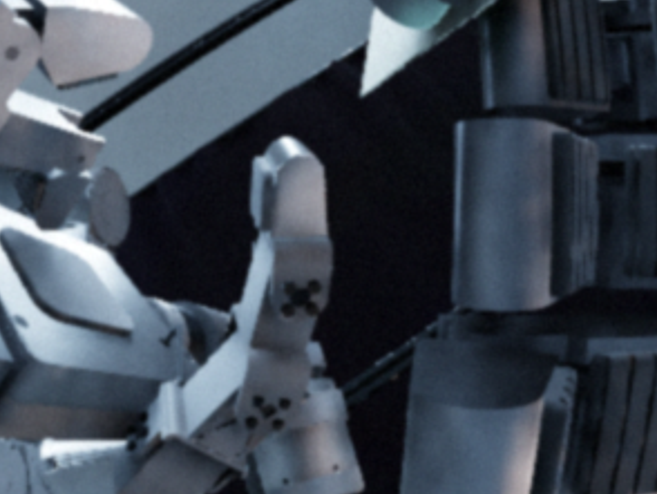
The distance from the camera to pixel (456, 88) minus the distance to pixel (653, 115) comes out to 1708 millimetres.
Pixel (291, 463) is at a depth of 347 millimetres.
Given pixel (253, 316) and pixel (541, 327), the farther one from the lens is pixel (253, 316).
Looking through the camera, pixel (329, 184) is about 1728 millimetres away.
Pixel (546, 320) sits 81 millimetres from the camera.
